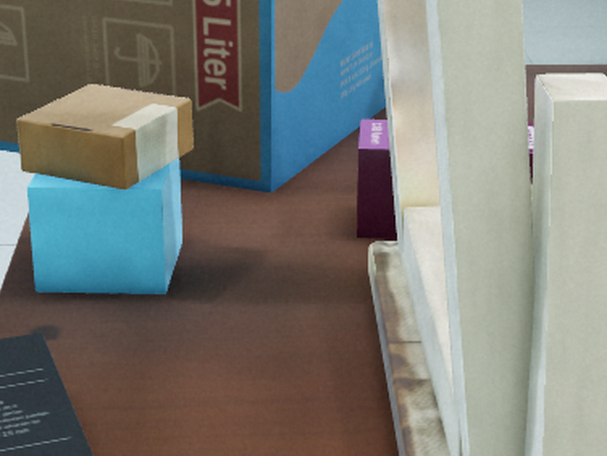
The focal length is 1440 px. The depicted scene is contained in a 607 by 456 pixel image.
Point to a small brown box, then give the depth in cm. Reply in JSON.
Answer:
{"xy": [75, 149], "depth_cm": 92.5}

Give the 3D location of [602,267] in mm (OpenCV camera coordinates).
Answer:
(128, 17, 610)

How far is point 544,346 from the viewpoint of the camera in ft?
2.032

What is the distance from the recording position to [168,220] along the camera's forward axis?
956 millimetres

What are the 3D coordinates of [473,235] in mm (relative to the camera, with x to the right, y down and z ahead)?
(74, 3, 624)

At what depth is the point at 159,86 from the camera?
1.120 meters

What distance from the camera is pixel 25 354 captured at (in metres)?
0.797

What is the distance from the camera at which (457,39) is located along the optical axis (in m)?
0.588

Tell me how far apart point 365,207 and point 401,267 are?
0.097 meters

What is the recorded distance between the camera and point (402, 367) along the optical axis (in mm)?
813

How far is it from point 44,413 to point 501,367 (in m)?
0.240

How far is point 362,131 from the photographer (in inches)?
40.96

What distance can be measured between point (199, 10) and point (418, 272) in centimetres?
33.7

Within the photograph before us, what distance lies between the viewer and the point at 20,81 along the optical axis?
3.839 ft

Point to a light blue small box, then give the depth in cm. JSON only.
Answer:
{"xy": [136, 220], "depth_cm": 93.0}
